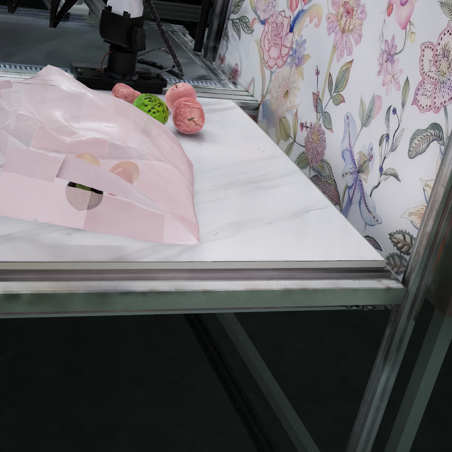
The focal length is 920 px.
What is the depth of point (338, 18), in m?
1.76
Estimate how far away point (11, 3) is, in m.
1.64
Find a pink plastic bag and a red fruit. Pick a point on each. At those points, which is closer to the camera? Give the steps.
Pink plastic bag: at (142, 168), depth ≈ 135.2 cm
Red fruit: at (189, 120), depth ≈ 177.9 cm
Depths: 135.2 < 177.9
Answer: pink plastic bag
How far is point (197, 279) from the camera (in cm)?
136.7
